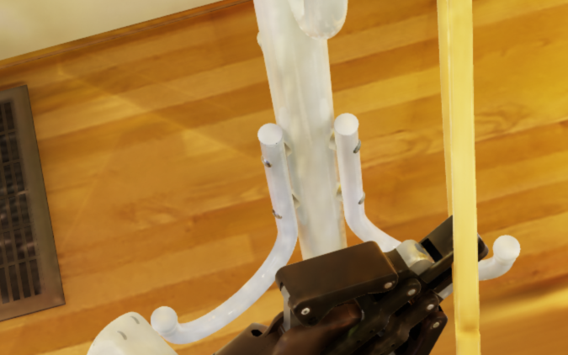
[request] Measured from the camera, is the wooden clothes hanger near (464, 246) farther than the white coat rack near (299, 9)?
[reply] yes
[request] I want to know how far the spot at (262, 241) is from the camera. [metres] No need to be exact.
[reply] 1.9 m
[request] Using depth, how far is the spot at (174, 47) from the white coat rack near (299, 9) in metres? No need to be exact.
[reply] 1.7 m
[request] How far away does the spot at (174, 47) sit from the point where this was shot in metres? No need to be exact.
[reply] 2.1 m
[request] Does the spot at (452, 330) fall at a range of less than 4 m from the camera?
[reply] yes
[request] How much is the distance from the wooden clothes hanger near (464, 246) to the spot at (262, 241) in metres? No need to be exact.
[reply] 1.4 m
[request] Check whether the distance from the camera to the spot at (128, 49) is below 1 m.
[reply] no
